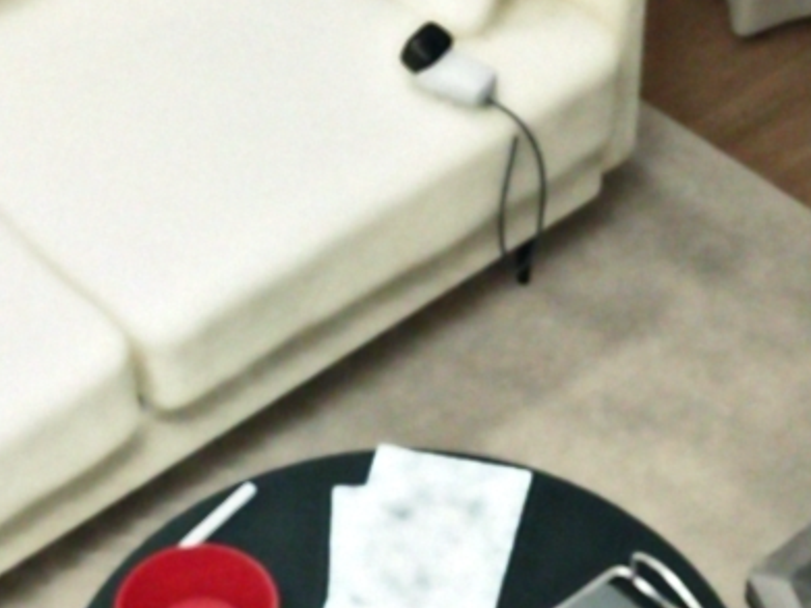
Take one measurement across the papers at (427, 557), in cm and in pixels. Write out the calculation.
Physical size ≈ 17.6 cm
Endpoints: (332, 541), (503, 571)
Apparent size = √((503 - 332)² + (571 - 541)²) = 174 px
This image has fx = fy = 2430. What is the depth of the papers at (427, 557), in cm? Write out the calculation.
Distance = focal length · physical size / apparent size = 2430 · 17.6 / 174 = 245.8 cm
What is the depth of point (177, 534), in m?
2.511
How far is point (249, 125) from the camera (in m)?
2.943
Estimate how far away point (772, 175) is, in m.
3.474
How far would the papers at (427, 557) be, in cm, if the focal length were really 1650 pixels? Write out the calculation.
Distance = focal length · physical size / apparent size = 1650 · 17.6 / 174 = 166.9 cm
